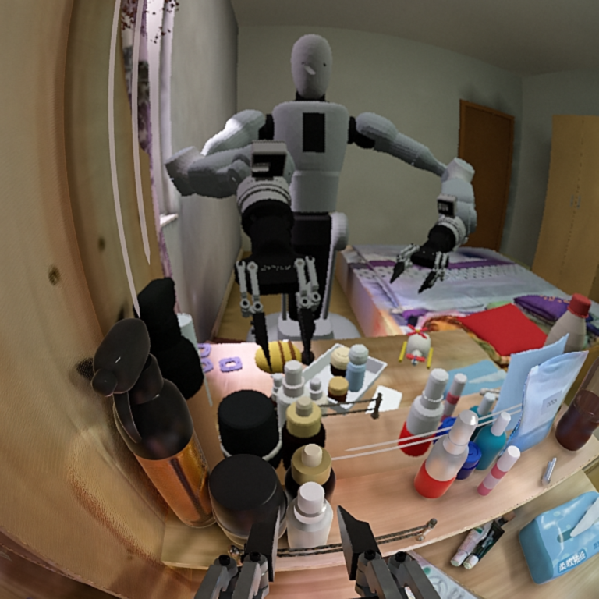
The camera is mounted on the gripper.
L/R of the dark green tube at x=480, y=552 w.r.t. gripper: Right
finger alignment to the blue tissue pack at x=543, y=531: Right: 290 mm, then down: 142 mm
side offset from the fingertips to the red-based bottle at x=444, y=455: Right: 119 mm
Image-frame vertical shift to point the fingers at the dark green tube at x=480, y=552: Down
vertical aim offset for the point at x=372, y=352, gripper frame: Up: 101 mm
